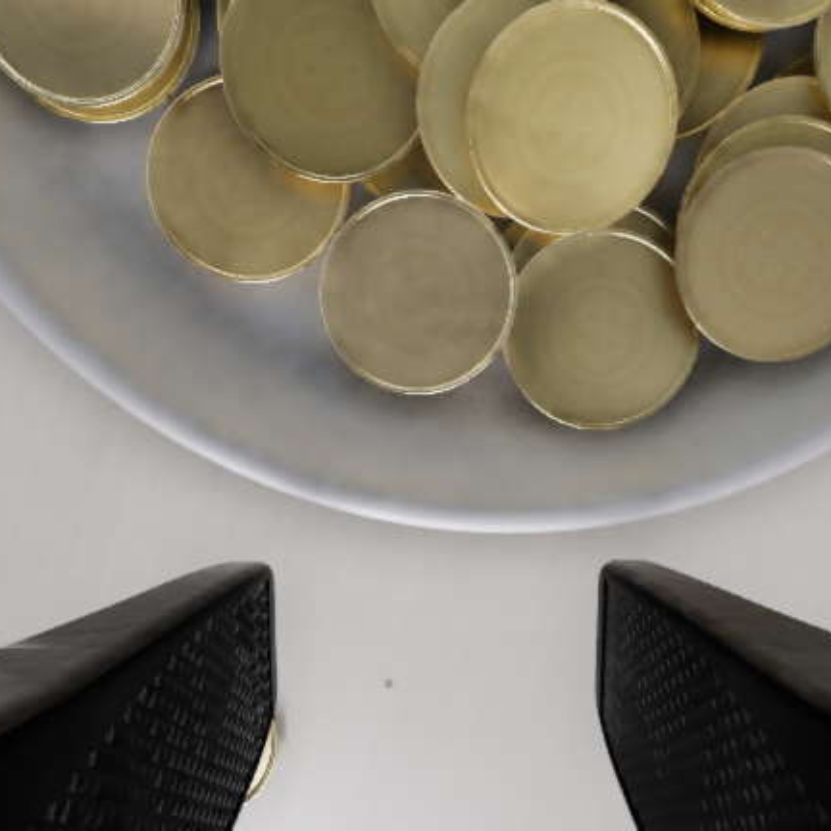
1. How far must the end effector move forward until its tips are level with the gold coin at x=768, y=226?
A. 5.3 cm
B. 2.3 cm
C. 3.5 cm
B. 2.3 cm
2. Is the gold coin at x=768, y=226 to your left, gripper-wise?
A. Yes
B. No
B. No
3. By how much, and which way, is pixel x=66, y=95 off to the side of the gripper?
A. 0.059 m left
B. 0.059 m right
A. 0.059 m left
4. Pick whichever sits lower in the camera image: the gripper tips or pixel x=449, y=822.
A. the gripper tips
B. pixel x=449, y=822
B. pixel x=449, y=822
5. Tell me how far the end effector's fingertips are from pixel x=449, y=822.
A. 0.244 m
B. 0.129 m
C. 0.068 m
C. 0.068 m
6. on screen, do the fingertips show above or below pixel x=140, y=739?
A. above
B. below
A. above
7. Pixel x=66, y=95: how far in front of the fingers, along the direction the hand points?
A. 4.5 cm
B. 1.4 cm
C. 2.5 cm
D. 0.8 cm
C. 2.5 cm
